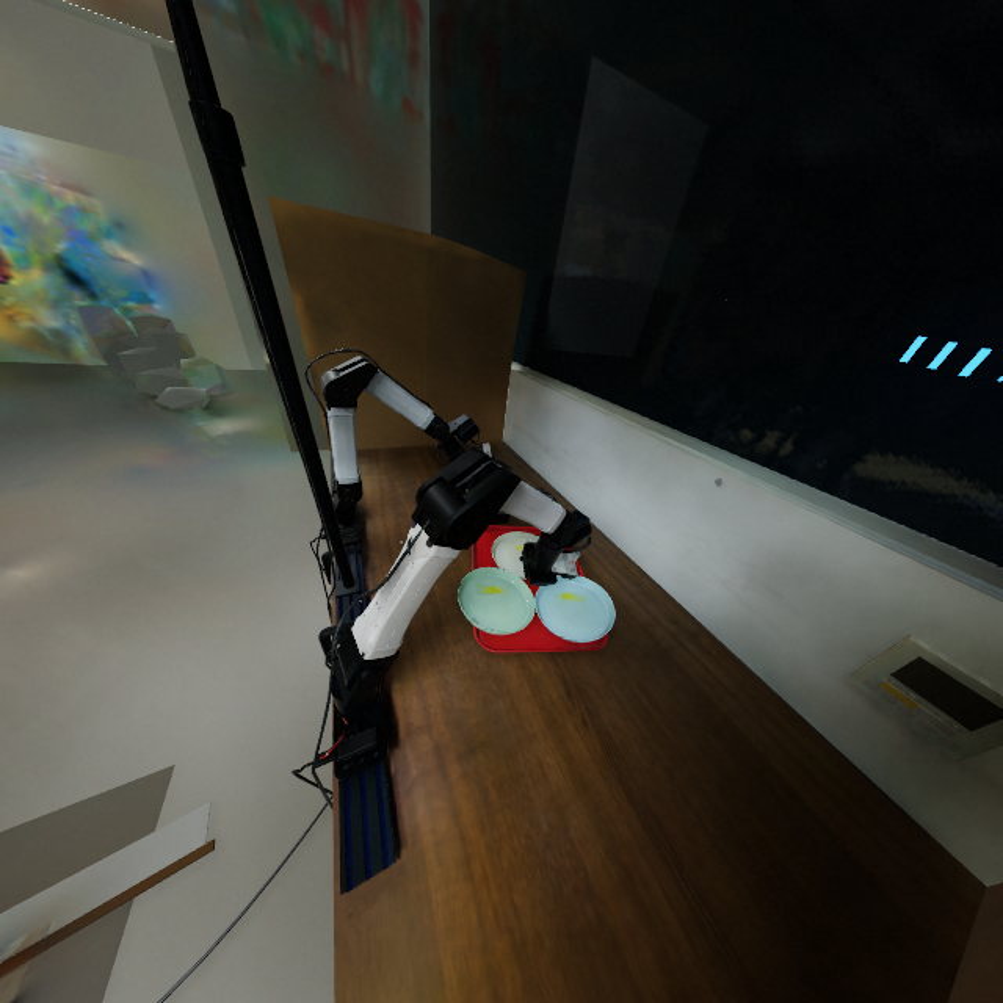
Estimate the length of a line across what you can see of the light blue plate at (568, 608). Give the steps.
Real size ≈ 18.3 cm
Edge pixels: (535, 608), (613, 608)
Apparent size = 613 - 535 = 78 px
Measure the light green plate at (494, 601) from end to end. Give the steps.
Real size ≈ 18.2 cm
Edge pixels: (460, 583), (531, 618)
Apparent size = √((531 - 460)² + (618 - 583)²) = 79 px
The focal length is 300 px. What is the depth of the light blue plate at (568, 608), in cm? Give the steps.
Depth = focal length · real size / apparent size = 300 · 18.3 / 78 = 70.4 cm
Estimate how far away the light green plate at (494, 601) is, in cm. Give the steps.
Depth = focal length · real size / apparent size = 300 · 18.2 / 79 = 69.1 cm
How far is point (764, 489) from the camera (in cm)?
58.3
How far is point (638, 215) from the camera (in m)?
0.775
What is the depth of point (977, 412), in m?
0.393
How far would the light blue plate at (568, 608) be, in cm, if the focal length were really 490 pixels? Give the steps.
Depth = focal length · real size / apparent size = 490 · 18.3 / 78 = 115.0 cm
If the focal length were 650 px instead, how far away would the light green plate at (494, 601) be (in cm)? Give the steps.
Depth = focal length · real size / apparent size = 650 · 18.2 / 79 = 149.7 cm
